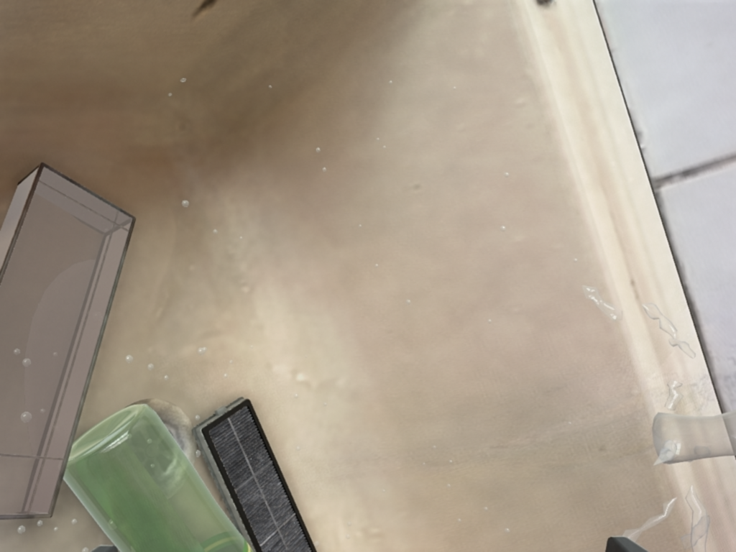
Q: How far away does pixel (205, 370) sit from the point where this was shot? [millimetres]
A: around 452 mm
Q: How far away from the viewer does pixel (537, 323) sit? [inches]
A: around 14.3 in
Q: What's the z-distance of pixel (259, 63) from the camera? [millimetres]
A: around 412 mm
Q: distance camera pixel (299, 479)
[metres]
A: around 0.482 m
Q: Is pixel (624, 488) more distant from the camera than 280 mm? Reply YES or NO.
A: YES
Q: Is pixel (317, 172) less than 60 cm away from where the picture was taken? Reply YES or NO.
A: YES
